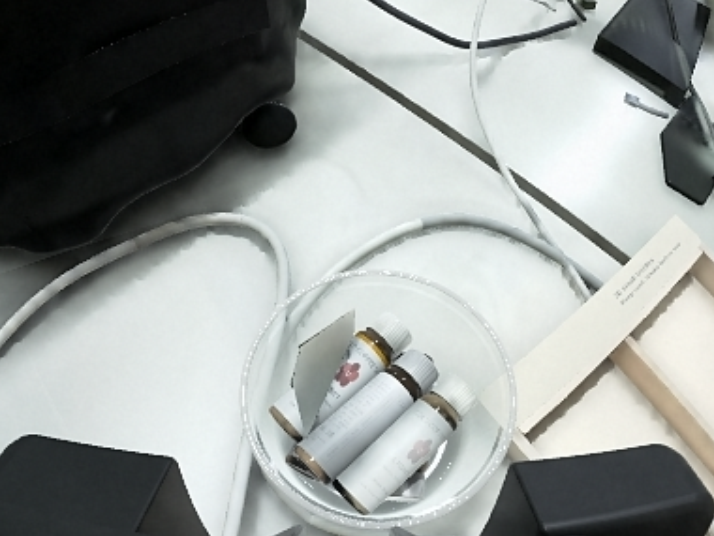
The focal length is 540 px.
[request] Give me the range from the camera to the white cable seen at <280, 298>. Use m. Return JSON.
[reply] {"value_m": 0.296}
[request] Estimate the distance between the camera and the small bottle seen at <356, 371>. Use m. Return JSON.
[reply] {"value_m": 0.252}
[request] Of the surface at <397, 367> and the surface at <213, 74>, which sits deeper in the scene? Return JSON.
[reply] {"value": "surface at <213, 74>"}
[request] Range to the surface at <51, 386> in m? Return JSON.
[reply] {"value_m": 0.283}
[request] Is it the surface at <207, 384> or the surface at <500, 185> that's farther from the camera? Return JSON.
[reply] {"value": "surface at <500, 185>"}
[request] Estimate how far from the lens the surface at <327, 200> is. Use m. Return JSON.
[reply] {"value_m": 0.364}
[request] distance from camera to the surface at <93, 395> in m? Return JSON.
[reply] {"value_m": 0.283}
